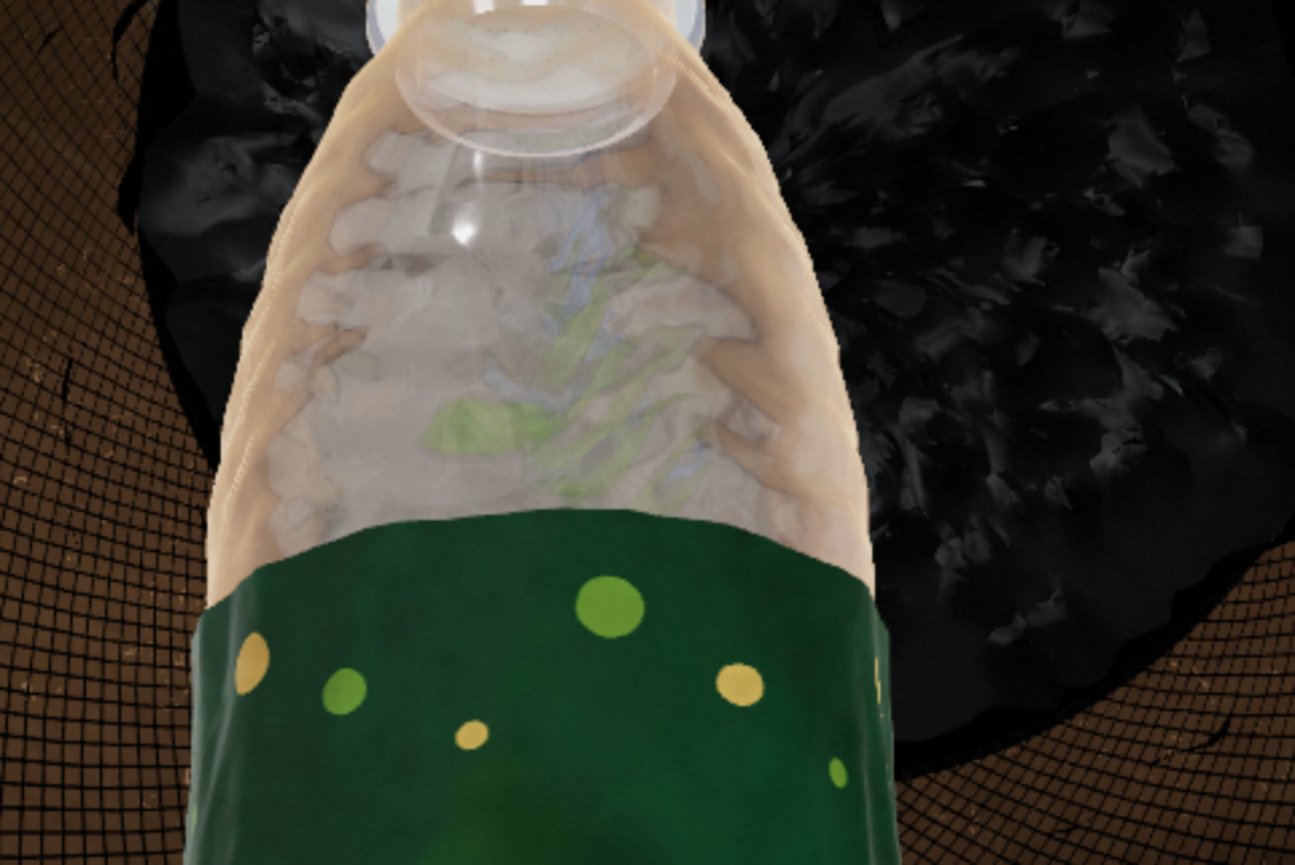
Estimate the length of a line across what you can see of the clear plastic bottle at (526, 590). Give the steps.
Real size ≈ 5.0 cm
Endpoints: (207, 590), (875, 590)
Apparent size = 875 − 207 = 668 px
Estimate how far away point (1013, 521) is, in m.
0.310
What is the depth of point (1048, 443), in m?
0.309
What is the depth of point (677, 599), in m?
0.138
